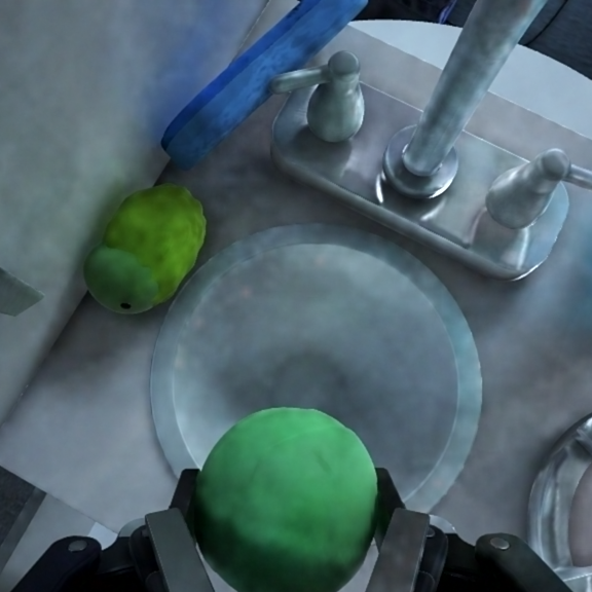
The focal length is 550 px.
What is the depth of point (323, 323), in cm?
33.6
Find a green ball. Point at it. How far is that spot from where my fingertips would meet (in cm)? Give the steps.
Where the fingertips would meet: pixel (284, 485), depth ≈ 20.2 cm
Green ball: pixel (312, 480), depth ≈ 16.4 cm
Ahead = object depth − fingertip depth = 16.4 − 20.2 = -3.8 cm
Right of the fingertips ≈ 0.8 cm
Down from the fingertips ≈ -1.2 cm
Distance = √(ahead² + right² + down²) = √((-3.8)² + 0.8² + (-1.2)²) = 4.1 cm
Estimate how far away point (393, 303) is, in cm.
31.0
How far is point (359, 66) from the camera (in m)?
0.24
